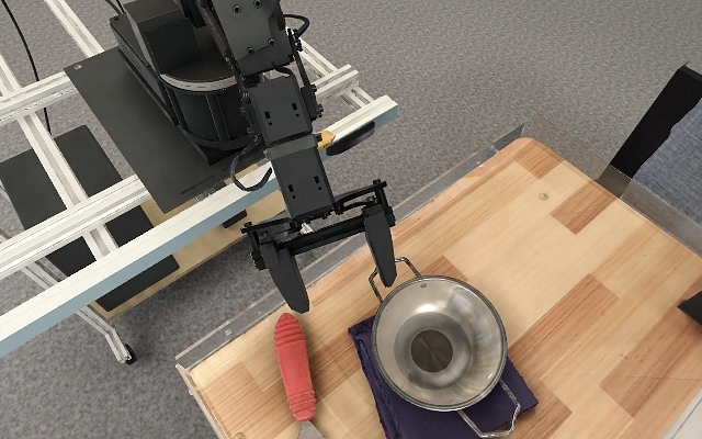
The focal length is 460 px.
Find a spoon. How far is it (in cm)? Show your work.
Pixel: (295, 370)
Edge pixels: (283, 380), (310, 374)
Apparent span = √((310 − 283)² + (380 − 374)²) = 28 px
Physical span ≈ 2.0 cm
Depth = focal length × physical span ÷ apparent span = 460 × 2.0 ÷ 28 = 32.9 cm
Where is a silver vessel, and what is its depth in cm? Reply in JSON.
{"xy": [439, 363], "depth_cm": 34.6}
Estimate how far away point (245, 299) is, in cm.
102.8
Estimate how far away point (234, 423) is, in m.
0.331
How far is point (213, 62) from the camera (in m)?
0.387
